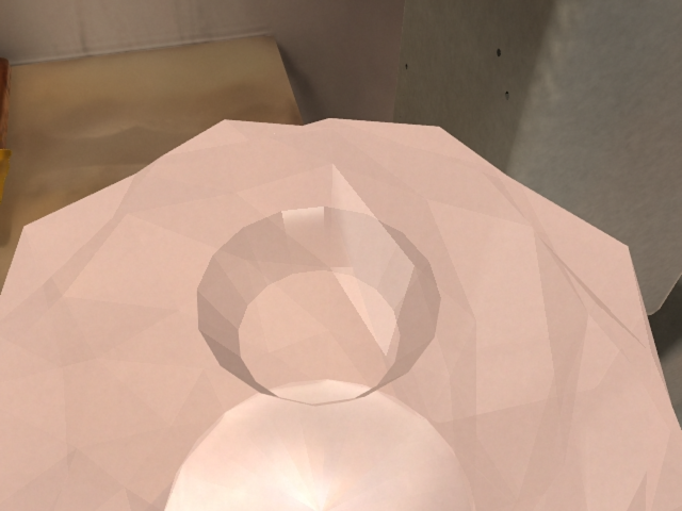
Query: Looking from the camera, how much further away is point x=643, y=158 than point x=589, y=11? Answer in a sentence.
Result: Point x=643, y=158 sits 8.0 centimeters further back.
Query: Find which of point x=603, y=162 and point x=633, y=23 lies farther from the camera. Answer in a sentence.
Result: Point x=603, y=162 is farther.
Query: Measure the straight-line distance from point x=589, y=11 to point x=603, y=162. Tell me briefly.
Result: Approximately 9.6 centimeters.
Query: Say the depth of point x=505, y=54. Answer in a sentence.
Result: It's 33.0 centimeters away.
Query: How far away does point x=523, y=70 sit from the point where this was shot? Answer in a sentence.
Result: It's roughly 31.5 centimeters from the lens.
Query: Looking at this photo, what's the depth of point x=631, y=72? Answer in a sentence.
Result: The camera is 31.0 centimeters from point x=631, y=72.
